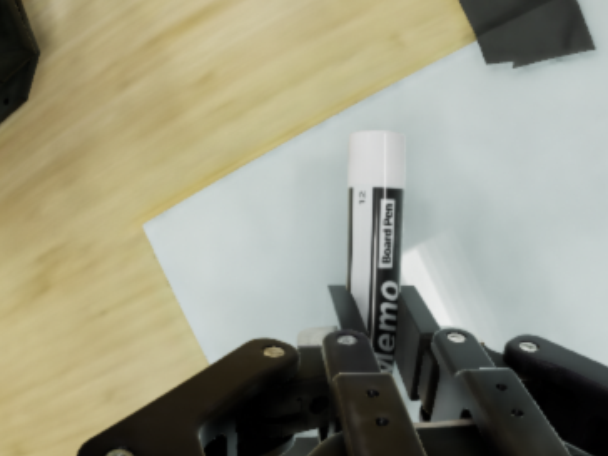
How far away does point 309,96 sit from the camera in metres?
0.20

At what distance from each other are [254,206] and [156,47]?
8.5 cm

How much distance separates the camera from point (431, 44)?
19.5 cm

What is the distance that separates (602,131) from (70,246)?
0.23 m

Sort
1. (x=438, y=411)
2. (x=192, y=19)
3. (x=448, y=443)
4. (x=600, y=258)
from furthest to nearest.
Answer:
(x=192, y=19)
(x=600, y=258)
(x=438, y=411)
(x=448, y=443)

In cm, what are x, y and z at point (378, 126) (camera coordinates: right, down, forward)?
(2.9, -3.9, 19.5)

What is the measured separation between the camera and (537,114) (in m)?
0.18

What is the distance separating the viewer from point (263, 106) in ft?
0.68

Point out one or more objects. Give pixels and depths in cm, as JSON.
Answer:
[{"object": "marker", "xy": [366, 283], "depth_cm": 15.6}, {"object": "black tape", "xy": [495, 4], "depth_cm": 18.9}]

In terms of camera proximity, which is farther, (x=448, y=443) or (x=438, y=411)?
(x=438, y=411)

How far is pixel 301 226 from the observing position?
0.657 feet

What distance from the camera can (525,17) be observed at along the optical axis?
0.602 ft

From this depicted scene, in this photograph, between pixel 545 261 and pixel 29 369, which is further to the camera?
pixel 29 369

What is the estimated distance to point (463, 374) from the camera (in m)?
0.10

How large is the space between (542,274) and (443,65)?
0.09 metres

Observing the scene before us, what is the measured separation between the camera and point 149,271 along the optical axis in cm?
21.5

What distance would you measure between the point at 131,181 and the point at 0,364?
122 millimetres

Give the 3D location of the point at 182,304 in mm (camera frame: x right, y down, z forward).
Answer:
(-49, 32, 208)
